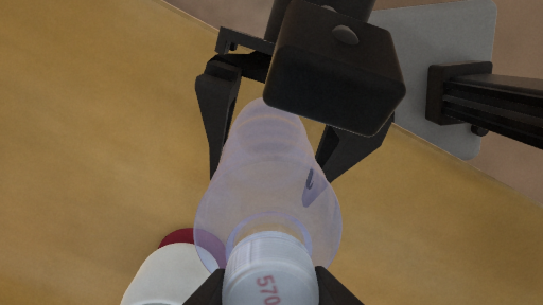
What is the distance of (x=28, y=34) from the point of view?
295 mm

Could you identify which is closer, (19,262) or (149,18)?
(149,18)

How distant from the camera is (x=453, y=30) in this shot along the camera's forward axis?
32.24 inches

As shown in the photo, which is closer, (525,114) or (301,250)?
(301,250)

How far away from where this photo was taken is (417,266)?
39.0cm

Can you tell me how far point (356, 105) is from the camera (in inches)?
3.69

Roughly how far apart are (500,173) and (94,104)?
1382 millimetres

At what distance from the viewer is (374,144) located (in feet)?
0.578

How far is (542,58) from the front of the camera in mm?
1039

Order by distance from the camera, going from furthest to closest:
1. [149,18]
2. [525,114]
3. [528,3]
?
1. [528,3]
2. [525,114]
3. [149,18]

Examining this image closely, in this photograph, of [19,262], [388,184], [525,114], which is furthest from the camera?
[525,114]

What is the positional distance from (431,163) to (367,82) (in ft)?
0.988

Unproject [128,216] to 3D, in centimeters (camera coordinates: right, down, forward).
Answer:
(-17.1, 7.7, 36.2)

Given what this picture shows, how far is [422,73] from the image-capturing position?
85.5 cm

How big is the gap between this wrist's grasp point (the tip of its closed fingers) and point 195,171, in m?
0.251

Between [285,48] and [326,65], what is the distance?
13 mm

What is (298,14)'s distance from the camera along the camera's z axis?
101 millimetres

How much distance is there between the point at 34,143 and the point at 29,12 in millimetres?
134

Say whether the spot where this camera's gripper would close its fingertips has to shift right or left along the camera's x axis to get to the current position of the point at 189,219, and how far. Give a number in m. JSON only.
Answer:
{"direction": "left", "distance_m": 0.099}

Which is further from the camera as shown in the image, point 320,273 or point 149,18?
point 149,18

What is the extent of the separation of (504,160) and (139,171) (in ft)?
4.344

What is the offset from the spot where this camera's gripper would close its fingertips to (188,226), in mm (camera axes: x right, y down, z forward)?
(-101, 43, 257)

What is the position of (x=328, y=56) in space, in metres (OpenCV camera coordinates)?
(0.017, -0.028, 0.088)

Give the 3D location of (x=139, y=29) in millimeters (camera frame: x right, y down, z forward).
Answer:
(-129, -121, 295)

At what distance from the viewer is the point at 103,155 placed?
1.103 feet

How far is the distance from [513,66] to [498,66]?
0.170 feet

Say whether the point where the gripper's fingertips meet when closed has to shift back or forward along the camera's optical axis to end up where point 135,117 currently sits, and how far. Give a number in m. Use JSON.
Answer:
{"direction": "forward", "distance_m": 0.213}
